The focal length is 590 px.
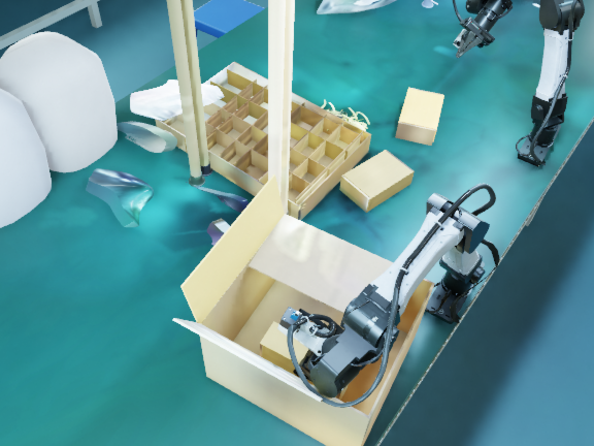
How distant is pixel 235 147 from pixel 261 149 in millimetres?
72

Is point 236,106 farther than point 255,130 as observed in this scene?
Yes

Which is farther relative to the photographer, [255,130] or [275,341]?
[255,130]

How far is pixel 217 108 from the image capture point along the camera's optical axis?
68.00 inches

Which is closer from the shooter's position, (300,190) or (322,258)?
(322,258)

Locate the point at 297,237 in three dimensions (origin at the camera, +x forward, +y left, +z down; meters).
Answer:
(1.219, -0.001, 0.031)

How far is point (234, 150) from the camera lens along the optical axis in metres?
1.65

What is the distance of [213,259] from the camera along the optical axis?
1.07 metres

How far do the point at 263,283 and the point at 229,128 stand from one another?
0.58 m

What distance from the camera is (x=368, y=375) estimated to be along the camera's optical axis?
1256 millimetres

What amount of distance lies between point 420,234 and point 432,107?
2.881ft

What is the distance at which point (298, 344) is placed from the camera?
113.3 centimetres

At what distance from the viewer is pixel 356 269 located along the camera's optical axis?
3.847 ft

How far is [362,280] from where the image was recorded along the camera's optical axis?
1157mm

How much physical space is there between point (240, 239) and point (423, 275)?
0.36m

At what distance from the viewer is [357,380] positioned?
4.093 ft

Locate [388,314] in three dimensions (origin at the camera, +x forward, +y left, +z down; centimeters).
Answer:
(92.3, -14.2, 14.2)
